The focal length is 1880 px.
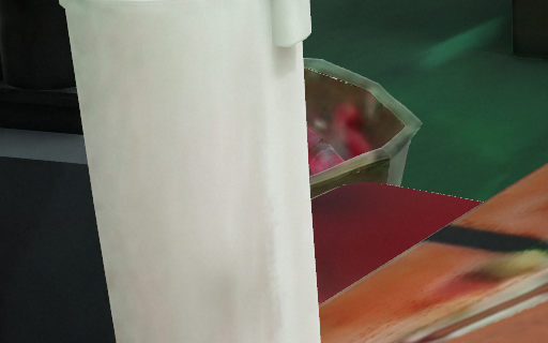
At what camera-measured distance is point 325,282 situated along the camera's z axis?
1.369 m

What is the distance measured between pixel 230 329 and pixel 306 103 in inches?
74.62

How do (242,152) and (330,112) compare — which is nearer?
(242,152)

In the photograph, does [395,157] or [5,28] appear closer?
[5,28]

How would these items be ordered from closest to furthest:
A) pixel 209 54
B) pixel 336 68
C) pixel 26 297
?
1. pixel 209 54
2. pixel 26 297
3. pixel 336 68

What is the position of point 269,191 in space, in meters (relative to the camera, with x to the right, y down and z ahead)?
(-0.001, 0.006, 0.550)

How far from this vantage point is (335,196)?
1.527m

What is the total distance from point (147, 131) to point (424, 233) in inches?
36.66

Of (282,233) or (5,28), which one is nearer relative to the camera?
(282,233)

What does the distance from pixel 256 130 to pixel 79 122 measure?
442 millimetres

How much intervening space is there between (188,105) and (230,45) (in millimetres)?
21

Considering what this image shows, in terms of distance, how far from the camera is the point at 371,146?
90.21 inches

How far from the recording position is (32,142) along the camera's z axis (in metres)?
0.968

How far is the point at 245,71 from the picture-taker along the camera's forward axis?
534 mm

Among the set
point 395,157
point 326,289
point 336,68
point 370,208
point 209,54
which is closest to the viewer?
point 209,54

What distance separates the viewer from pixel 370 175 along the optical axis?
6.732ft

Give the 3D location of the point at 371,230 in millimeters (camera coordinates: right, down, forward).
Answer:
(76, 46, 1461)

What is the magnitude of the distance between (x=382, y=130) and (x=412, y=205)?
2.521 feet

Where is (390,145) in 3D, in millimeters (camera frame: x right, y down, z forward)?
(129, -29, 2092)

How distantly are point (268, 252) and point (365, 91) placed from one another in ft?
5.831

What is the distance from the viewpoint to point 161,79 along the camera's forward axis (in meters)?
0.529

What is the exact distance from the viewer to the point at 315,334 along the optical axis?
0.582 metres

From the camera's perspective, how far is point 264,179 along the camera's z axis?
0.548 m
